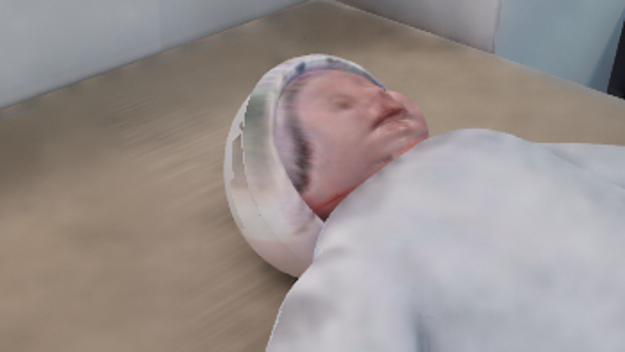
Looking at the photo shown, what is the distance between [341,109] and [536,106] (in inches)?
12.38

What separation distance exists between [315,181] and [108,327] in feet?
0.469

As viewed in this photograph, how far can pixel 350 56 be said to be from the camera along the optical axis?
800 millimetres

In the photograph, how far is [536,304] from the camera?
1.230 ft

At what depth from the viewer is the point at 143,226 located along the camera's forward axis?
1.851 ft

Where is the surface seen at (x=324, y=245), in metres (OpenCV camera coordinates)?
(0.005, 0.034, 0.433)

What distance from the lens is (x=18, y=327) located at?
1.563 feet

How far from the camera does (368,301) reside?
1.228 ft

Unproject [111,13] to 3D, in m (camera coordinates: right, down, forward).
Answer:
(-0.171, -0.138, 0.734)

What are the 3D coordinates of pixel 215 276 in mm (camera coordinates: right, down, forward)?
(-59, 60, 525)

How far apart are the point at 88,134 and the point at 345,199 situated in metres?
0.284

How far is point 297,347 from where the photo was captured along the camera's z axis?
13.74 inches

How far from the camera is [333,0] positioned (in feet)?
3.003

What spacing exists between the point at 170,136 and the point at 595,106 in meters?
0.342

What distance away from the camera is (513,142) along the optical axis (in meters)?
0.474

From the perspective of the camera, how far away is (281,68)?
49.0 cm
